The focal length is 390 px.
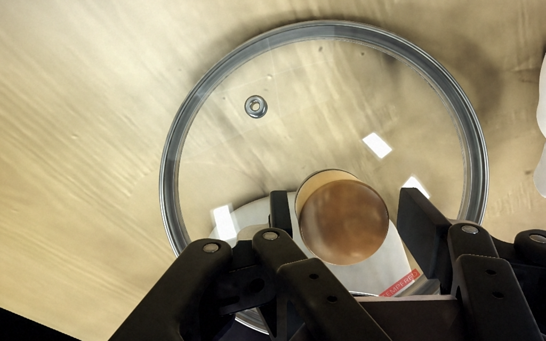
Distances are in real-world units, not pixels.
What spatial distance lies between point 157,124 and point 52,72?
59 mm

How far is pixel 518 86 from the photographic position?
0.712 feet

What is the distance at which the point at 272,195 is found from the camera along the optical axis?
15.6 cm

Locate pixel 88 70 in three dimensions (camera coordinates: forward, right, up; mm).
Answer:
(201, -96, 53)

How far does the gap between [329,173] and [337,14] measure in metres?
0.078

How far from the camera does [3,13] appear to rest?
17.9 centimetres

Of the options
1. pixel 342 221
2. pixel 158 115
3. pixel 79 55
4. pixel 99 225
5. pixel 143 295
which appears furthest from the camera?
pixel 143 295

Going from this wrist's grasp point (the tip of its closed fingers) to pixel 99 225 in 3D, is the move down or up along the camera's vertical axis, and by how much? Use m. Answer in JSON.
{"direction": "down", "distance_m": 0.026}

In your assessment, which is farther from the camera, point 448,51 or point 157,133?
point 157,133

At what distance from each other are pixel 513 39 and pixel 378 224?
128 mm

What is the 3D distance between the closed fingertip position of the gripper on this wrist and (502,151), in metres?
0.149

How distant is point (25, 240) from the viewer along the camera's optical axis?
0.307 metres

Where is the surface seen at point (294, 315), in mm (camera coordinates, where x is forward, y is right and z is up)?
(98, 5, -37)

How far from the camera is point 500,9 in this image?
7.29 inches

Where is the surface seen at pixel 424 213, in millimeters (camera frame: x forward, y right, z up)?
(140, 55, -16)

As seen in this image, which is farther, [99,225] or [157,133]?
[99,225]

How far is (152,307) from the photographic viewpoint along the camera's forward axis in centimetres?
9.0

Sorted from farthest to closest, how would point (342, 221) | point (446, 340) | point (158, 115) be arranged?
point (158, 115) → point (342, 221) → point (446, 340)

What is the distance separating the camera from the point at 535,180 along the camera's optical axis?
23.0 cm

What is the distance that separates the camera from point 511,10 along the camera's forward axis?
0.610 ft

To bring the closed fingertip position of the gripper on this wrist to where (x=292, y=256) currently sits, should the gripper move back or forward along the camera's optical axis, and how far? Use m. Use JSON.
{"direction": "back", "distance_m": 0.061}

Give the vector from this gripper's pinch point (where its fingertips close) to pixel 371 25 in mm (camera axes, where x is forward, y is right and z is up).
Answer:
(11, 16, 84)

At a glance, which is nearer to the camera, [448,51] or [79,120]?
[448,51]

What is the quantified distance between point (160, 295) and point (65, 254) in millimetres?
275

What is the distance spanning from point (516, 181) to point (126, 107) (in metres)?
0.267

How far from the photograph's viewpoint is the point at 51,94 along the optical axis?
0.211 metres
